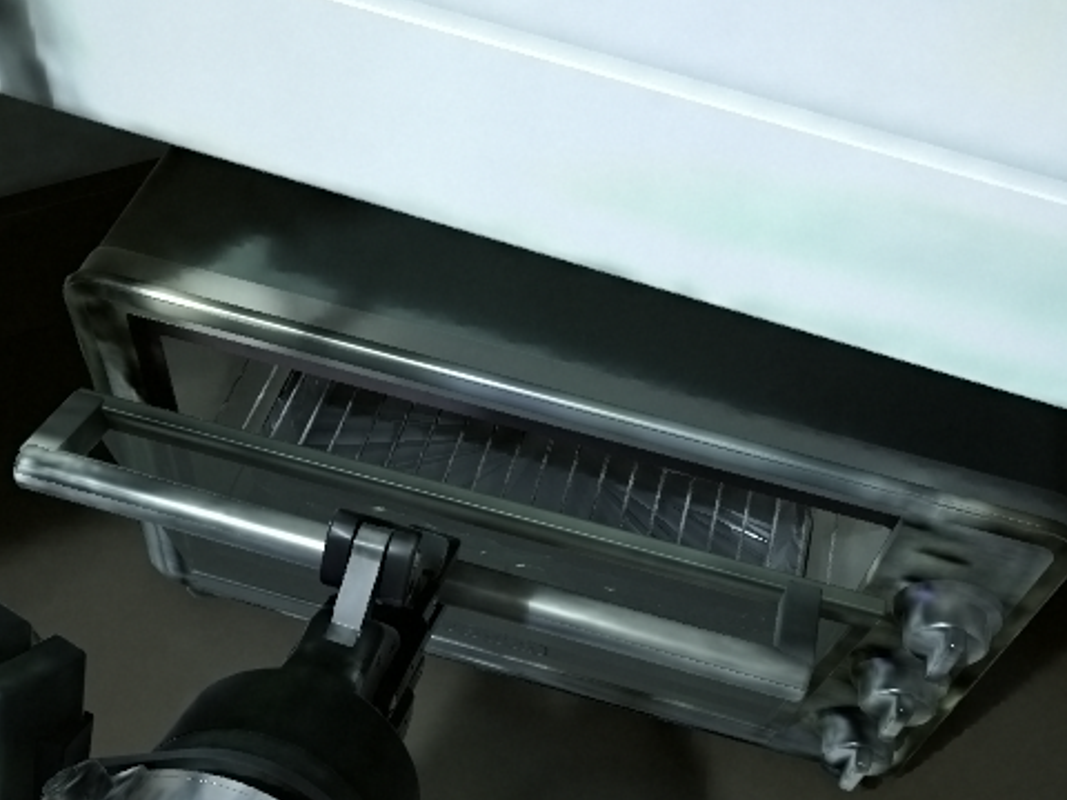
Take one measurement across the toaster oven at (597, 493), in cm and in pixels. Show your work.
Actual size ≈ 43.6 cm
Endpoints: (77, 339), (1028, 621)
Size in pixels = sqrt((1028 - 77)^2 + (621 - 339)^2) = 992 px
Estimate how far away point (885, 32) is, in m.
0.236
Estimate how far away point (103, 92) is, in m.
0.305
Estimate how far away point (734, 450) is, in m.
0.482
